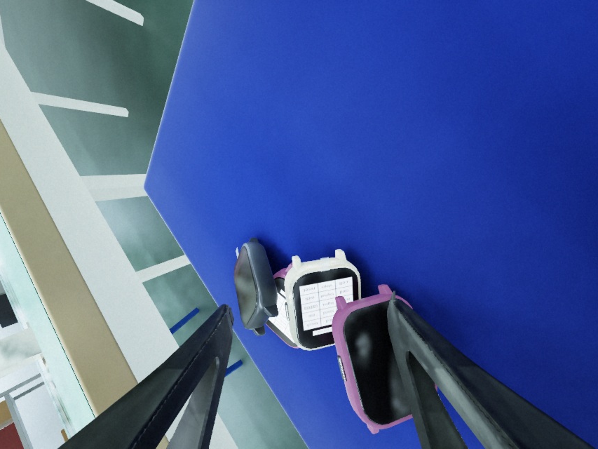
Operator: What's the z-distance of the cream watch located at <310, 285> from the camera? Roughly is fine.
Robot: 11 centimeters
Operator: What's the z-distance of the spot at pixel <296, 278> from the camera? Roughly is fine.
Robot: 11 centimeters
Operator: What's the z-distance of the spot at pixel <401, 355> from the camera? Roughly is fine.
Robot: 8 centimeters
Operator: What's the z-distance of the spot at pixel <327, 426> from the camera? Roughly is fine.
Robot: 17 centimeters
